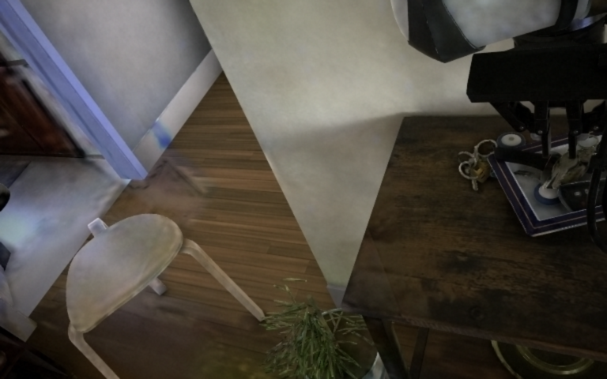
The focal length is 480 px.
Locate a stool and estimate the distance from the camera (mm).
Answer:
[103,264], 1187 mm

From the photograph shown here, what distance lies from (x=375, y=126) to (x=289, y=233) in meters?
0.926

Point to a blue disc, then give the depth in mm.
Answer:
[553, 200], 579 mm

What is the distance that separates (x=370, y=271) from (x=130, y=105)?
1.815 metres

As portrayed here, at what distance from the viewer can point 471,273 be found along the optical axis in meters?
0.561

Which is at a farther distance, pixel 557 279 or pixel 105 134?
pixel 105 134

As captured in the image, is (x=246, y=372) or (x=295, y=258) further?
(x=295, y=258)

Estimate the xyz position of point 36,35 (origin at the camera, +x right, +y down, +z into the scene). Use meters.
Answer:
(-0.953, -0.552, 1.705)

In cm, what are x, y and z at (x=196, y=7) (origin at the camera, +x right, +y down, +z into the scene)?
(-17.6, -29.9, 78.4)

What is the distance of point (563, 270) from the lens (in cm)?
53.1

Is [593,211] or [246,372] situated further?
[246,372]

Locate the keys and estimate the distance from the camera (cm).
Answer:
(474, 172), 65.7 cm

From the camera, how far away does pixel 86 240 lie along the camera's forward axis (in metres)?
2.033

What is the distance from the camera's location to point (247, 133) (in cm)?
221.0

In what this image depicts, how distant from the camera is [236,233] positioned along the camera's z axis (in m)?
1.794

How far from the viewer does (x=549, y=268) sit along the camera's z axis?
53.7cm

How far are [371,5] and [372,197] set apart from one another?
43.3cm

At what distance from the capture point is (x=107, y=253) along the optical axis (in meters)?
1.208

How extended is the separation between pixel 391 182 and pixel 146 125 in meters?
1.778

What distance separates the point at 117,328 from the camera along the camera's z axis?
1.653m

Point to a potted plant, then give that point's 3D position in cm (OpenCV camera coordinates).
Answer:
(321, 354), at (3.5, 32.6, 94.0)
